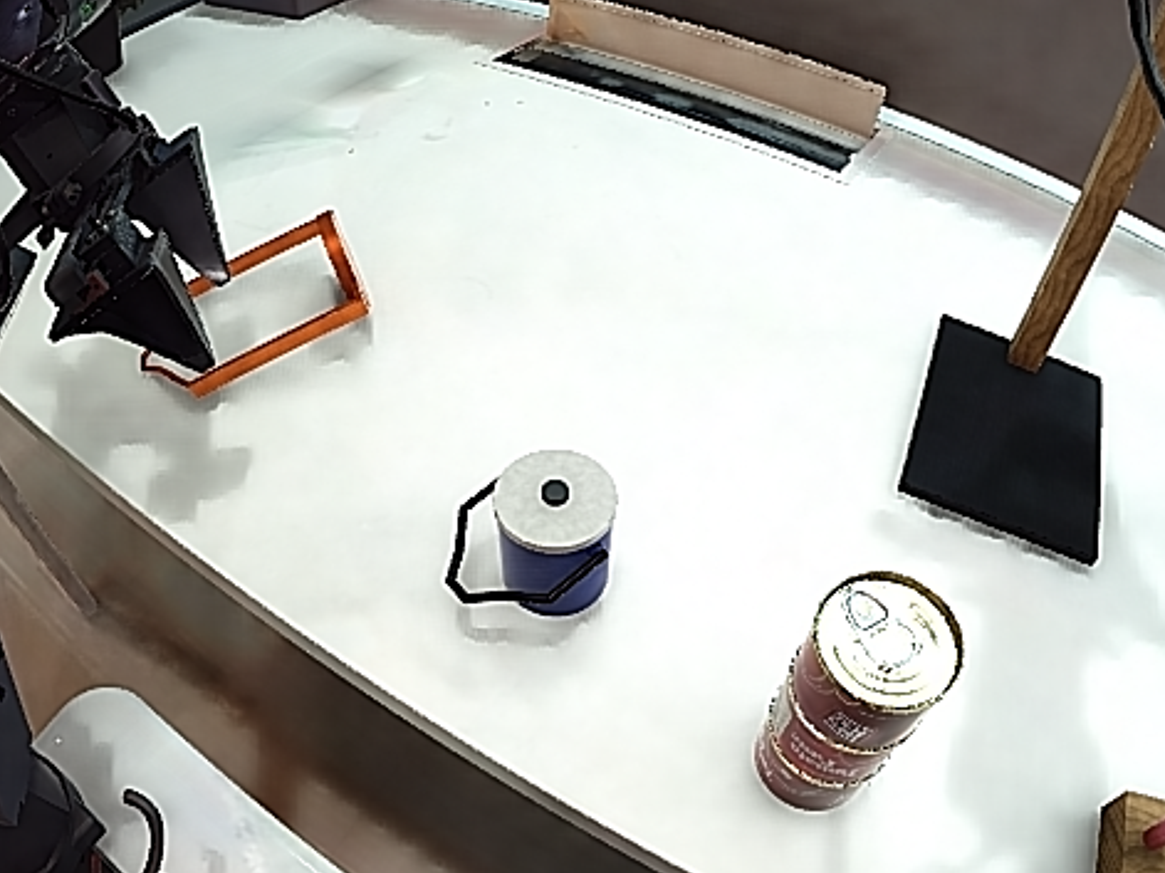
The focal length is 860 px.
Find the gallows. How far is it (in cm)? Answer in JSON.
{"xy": [1030, 466], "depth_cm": 48.1}
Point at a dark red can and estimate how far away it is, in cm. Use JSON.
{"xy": [829, 701], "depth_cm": 27.9}
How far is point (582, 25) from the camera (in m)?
0.79
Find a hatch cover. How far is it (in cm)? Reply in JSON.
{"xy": [622, 45], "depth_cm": 79.0}
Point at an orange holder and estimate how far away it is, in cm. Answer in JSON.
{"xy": [302, 332], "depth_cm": 45.4}
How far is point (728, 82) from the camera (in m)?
0.77
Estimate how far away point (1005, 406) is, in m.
0.51
